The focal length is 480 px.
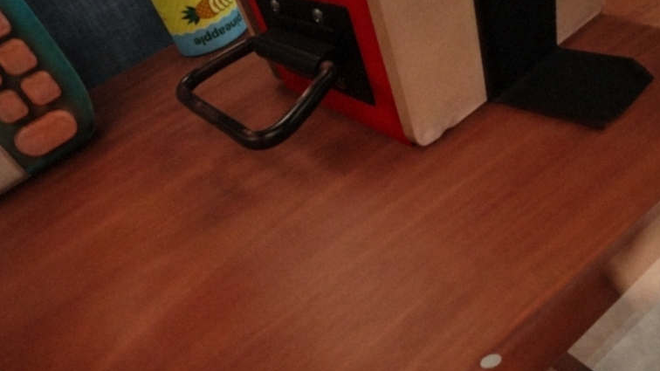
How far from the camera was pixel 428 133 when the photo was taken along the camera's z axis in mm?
208

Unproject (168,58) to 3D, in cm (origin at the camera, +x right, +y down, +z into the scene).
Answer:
(-13.9, -10.9, 41.1)

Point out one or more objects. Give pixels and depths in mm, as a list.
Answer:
- light wooden box (419,32): 182 mm

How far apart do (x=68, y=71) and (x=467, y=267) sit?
0.274 m

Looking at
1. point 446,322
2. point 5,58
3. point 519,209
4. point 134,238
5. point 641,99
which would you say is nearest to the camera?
point 446,322

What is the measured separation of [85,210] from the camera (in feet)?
0.877

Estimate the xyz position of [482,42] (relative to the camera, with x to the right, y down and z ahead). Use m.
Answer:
(0.065, -0.061, 0.204)

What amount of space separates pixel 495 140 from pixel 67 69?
0.859ft

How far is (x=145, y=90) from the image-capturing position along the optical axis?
0.374 m

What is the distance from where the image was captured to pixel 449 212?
0.182 meters

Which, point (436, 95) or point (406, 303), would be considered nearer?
point (406, 303)

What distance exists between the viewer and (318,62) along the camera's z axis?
8.10 inches

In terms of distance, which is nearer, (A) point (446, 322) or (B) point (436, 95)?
(A) point (446, 322)

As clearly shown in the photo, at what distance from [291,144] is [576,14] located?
15.7 cm

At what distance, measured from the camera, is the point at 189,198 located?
24.4 cm

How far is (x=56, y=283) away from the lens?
227mm

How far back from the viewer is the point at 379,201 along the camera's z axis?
0.199 m

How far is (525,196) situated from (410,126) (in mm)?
54
